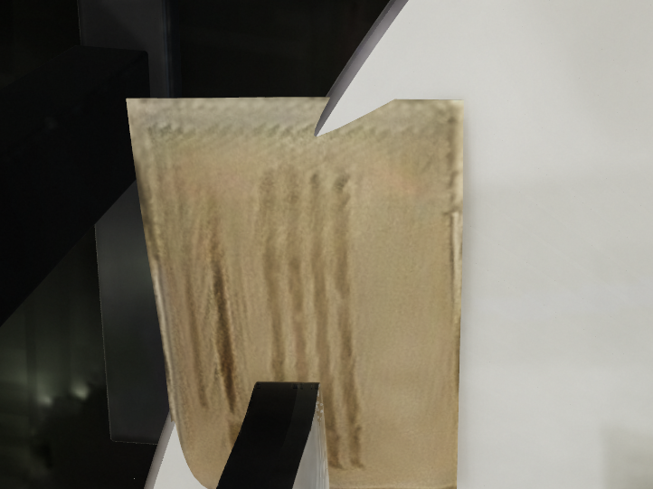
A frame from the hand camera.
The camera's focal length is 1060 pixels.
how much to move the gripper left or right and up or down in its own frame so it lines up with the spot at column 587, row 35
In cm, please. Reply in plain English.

The alignment correction needed for the spot at column 587, row 35 in the end effector's frame is 0.4 cm to the right and 4.2 cm up.

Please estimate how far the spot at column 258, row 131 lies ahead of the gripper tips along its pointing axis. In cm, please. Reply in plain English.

The gripper's remaining advance to be level with the spot at column 258, row 131 is 3.7 cm.

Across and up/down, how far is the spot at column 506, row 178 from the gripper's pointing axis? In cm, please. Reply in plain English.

The sideways and vertical offset from the gripper's axis to the spot at column 506, row 178 is 0.7 cm to the left and 2.2 cm up.

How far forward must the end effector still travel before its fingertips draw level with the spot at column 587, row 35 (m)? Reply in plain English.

Moving straight along its axis, the tool tip reaches the level of the spot at column 587, row 35 after 0.036 m.

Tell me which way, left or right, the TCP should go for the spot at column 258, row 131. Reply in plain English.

Relative to the end effector, the spot at column 258, row 131 falls on the left.

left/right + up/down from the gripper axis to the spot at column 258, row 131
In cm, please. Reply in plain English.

In the gripper frame, pointing the fingers straight at the spot at column 258, row 131 calls for a shift of 4.3 cm to the left and 2.9 cm up.

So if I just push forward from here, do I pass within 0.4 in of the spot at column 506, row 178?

no

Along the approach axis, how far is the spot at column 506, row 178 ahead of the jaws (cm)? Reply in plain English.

Projected onto the approach axis, the distance from the fingertips to the spot at column 506, row 178 comes to 3.6 cm.

